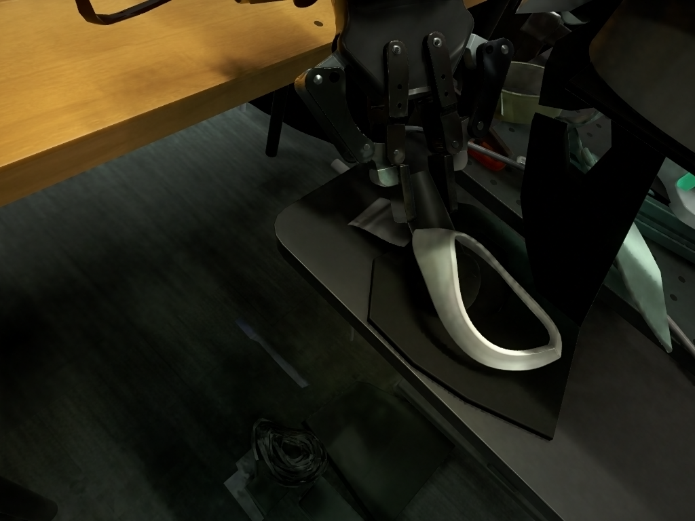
<question>The surface at (538,421) or the surface at (117,377): which one is farther away from the camera?</question>
<answer>surface at (117,377)</answer>
<question>How far is the surface at (518,228) from where the picture was taken? Report lengths in centimetres. Roughly is fine. Just the number.</question>
<answer>34</answer>
<question>At what distance from the camera does the surface at (468,49) appear? Report lengths in centimetres. Roughly is fine. Just the number.</question>
<answer>27</answer>
<question>Has the surface at (308,412) got more than 200 cm of space between it and the camera? Write 1 for yes and 0 for no.</question>
<answer>0</answer>
<question>camera to the surface at (591,47) distance pls
Report lengths in centimetres. Roughly is fine. Just the number.</question>
<answer>21</answer>
<question>What depth does the camera see the surface at (418,133) at? Report lengths in centimetres. Roughly is fine. Just the number.</question>
<answer>38</answer>
